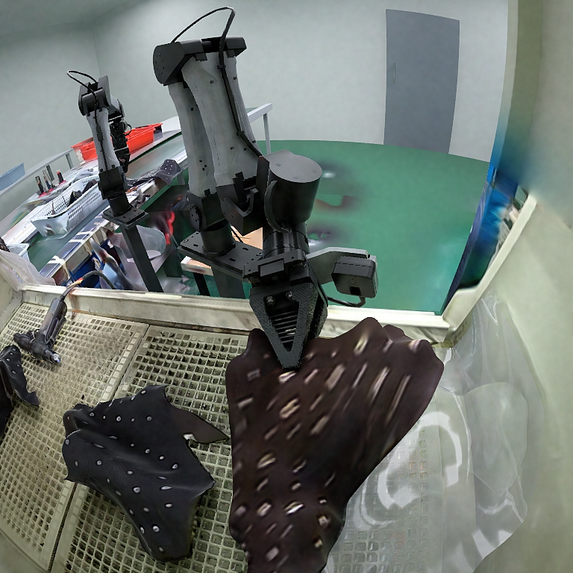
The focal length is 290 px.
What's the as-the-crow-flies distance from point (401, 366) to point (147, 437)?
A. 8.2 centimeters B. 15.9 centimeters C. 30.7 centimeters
C
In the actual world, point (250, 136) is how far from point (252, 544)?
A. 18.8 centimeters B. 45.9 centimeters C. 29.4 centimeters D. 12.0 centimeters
B
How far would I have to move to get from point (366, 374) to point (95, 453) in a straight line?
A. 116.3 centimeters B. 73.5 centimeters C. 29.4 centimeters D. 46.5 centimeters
C
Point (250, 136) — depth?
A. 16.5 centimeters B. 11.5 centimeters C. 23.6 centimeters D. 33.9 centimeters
D
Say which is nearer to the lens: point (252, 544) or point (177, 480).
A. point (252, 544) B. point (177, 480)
A
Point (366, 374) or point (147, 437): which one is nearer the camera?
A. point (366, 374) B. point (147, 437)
A
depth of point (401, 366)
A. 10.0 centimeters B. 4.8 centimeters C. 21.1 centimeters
C
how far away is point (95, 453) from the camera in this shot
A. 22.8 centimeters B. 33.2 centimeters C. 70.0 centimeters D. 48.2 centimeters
A
